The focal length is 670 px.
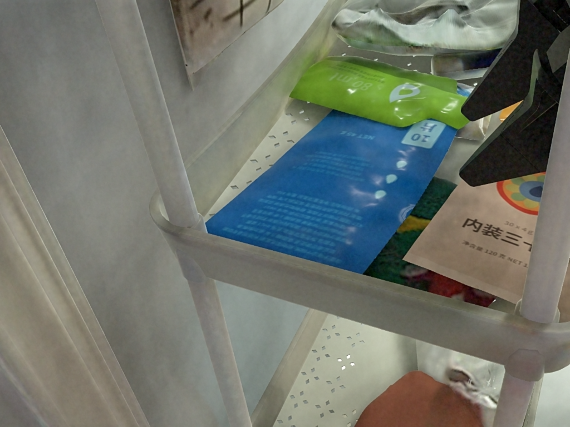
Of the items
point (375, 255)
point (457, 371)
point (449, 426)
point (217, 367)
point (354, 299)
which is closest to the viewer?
point (354, 299)

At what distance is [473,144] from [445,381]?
271mm

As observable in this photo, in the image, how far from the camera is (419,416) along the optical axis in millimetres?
588

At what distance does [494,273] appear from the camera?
0.328 m

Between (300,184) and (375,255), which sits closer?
(375,255)

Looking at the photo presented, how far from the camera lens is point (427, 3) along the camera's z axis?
51.1cm

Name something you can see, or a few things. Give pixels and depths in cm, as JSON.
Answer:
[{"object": "green pouch", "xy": [359, 95], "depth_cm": 46.3}]

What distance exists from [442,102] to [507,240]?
13.1 centimetres

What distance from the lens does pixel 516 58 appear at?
15.22 inches

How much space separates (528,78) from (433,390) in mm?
326

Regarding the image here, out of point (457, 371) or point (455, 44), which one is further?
point (457, 371)

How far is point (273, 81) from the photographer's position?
1.456 feet

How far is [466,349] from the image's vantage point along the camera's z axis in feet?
1.036

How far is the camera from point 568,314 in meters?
0.309

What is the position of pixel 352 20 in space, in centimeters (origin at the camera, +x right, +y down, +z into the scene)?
(5.2, -14.8, 51.2)

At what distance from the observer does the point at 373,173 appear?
1.302 feet

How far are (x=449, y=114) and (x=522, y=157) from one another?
0.389 feet

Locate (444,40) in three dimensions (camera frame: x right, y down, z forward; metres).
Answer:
(0.114, -0.124, 0.477)
